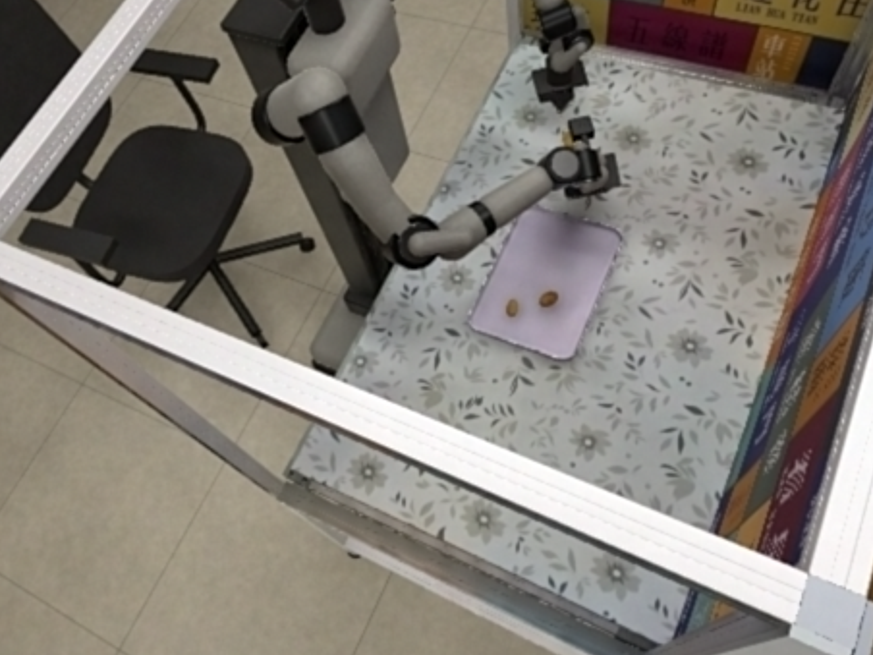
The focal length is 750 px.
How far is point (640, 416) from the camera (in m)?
1.322
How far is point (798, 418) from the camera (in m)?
0.849
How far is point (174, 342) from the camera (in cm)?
57.5
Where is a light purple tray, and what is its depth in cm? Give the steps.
Location: (574, 265)
Opposite edges: (494, 259), (598, 301)
Apparent size = sqrt((598 - 494)**2 + (301 - 259)**2) = 112 px
Real size ~ 21.9 cm
Depth = focal length * real size / apparent size = 750 * 21.9 / 112 = 146.7 cm
